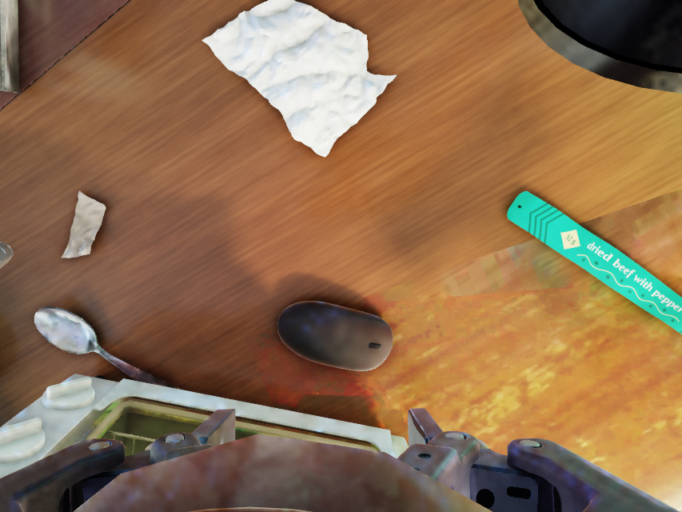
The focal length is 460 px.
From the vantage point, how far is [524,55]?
42.5 cm

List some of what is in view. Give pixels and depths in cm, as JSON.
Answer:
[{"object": "green long flat package", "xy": [560, 231], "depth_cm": 44.7}, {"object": "spoon", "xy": [69, 325], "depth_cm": 48.6}, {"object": "white crumpled paper towel", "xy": [330, 52], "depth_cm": 40.9}, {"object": "black computer mouse", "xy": [314, 329], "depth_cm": 45.1}]

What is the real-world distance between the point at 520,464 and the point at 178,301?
422mm

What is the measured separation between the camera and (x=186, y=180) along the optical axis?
0.45m

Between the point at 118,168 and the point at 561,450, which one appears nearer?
the point at 561,450

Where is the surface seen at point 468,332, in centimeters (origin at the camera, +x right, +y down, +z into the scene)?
(13.3, 8.0, 48.1)

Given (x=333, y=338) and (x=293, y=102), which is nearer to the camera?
(x=293, y=102)

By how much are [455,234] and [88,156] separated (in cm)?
37.0

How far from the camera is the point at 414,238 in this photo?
462mm

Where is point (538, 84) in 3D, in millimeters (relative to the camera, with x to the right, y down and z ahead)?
(184, -160, 430)

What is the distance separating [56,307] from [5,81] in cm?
21.7

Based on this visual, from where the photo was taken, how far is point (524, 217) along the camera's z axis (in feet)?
1.47

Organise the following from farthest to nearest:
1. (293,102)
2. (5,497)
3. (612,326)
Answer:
(612,326)
(293,102)
(5,497)

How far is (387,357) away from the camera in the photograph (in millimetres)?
488

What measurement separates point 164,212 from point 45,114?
14.3 cm

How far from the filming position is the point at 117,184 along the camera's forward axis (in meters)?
0.46

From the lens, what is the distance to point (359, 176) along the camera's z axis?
1.478 ft

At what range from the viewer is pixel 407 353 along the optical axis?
1.598 feet
